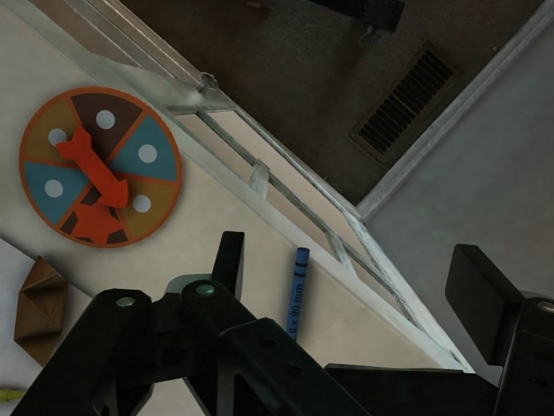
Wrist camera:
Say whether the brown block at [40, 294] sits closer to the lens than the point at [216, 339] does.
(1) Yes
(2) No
2
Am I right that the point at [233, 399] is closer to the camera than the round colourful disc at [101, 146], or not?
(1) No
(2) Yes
2
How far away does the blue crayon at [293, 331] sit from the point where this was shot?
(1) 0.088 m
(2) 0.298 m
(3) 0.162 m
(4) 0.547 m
2
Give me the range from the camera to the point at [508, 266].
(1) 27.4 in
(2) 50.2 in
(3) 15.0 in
1
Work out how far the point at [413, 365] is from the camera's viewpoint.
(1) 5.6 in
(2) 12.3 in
2
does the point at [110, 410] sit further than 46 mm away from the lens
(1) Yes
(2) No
1
